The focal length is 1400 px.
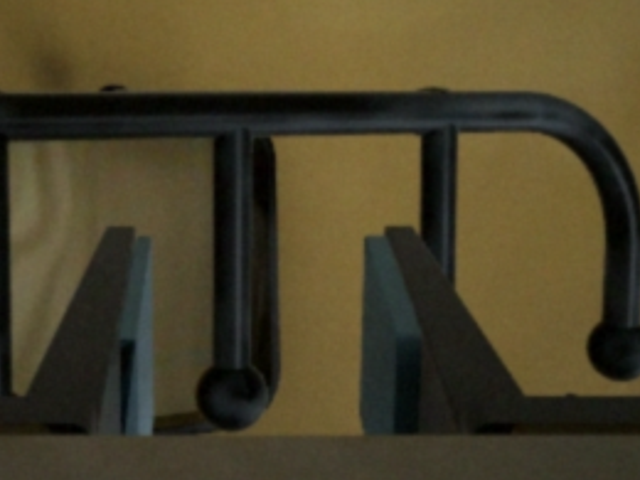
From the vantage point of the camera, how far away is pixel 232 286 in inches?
9.60

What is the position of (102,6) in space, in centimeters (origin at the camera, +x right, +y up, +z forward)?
(-6.8, 7.3, 43.0)

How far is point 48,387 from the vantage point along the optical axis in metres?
0.148

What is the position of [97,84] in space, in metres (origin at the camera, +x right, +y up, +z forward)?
(-0.069, 0.048, 0.431)

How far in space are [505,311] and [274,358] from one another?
122mm

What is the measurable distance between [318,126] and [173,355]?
0.645 ft

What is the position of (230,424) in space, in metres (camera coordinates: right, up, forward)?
(-0.016, -0.032, 0.245)

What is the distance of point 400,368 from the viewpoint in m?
0.168

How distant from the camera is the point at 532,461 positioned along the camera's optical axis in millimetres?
121

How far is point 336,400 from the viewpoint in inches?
19.05

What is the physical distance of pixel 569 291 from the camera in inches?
21.15

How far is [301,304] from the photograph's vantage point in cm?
47.5

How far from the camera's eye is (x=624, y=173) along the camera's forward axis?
0.287 metres

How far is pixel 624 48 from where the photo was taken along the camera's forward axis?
21.49 inches
